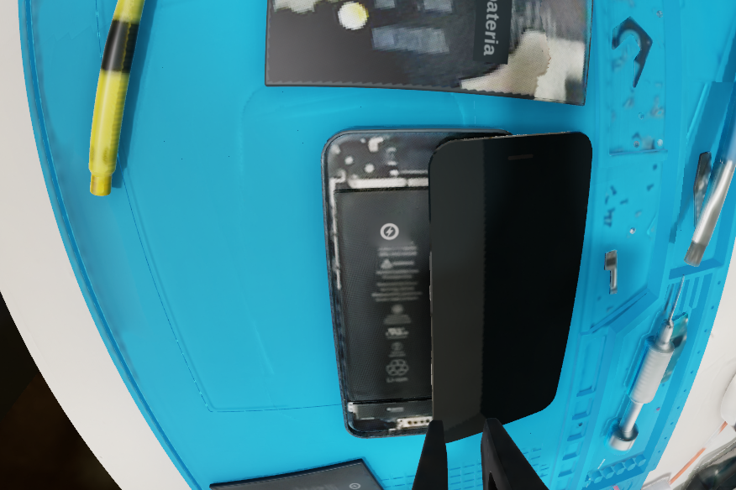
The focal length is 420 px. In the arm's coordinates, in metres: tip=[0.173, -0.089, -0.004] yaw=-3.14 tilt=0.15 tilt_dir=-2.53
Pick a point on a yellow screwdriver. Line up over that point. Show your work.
Yellow screwdriver: at (134, 1)
Where the gripper would land: (434, 339)
Gap right in the image ≈ -0.096 m
Gap up in the image ≈ 0.122 m
Image right, in the arm's axes = (cos(yaw), sin(yaw)) = (cos(-3.14), sin(-3.14)) = (-1.000, -0.002)
Image up, in the arm's axes = (-sin(yaw), cos(yaw)) = (0.002, -1.000)
Move = gap right × image right + gap up × image up = -0.096 × (-1.000, -0.002) + 0.122 × (0.002, -1.000) = (0.096, -0.122) m
New position = tip + move = (0.173, -0.089) + (0.096, -0.122) = (0.269, -0.211) m
Length of the move = √(0.096² + (-0.122)²) = 0.155 m
Already lined up (within 0.02 m)? 0.155 ≥ 0.02, so no
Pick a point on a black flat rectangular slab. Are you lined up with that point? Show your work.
Black flat rectangular slab: at (502, 18)
Where the gripper would land: (434, 339)
Gap right in the image ≈ 0.022 m
Gap up in the image ≈ 0.111 m
Image right, in the arm's axes = (cos(yaw), sin(yaw)) = (cos(-3.14), sin(-3.14)) = (-1.000, -0.002)
Image up, in the arm's axes = (-sin(yaw), cos(yaw)) = (0.002, -1.000)
Move = gap right × image right + gap up × image up = 0.022 × (-1.000, -0.002) + 0.111 × (0.002, -1.000) = (-0.022, -0.111) m
New position = tip + move = (0.173, -0.089) + (-0.022, -0.111) = (0.151, -0.200) m
Length of the move = √((-0.022)² + (-0.111)²) = 0.113 m
Lined up (within 0.02 m)? 0.113 ≥ 0.02, so no
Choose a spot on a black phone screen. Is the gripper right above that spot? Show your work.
Black phone screen: at (517, 185)
Where the gripper would land: (434, 339)
Gap right in the image ≈ 0.028 m
Gap up in the image ≈ 0.056 m
Image right, in the arm's axes = (cos(yaw), sin(yaw)) = (cos(-3.14), sin(-3.14)) = (-1.000, -0.002)
Image up, in the arm's axes = (-sin(yaw), cos(yaw)) = (0.002, -1.000)
Move = gap right × image right + gap up × image up = 0.028 × (-1.000, -0.002) + 0.056 × (0.002, -1.000) = (-0.028, -0.056) m
New position = tip + move = (0.173, -0.089) + (-0.028, -0.056) = (0.145, -0.145) m
Length of the move = √((-0.028)² + (-0.056)²) = 0.063 m
Lined up (within 0.02 m)? 0.063 ≥ 0.02, so no
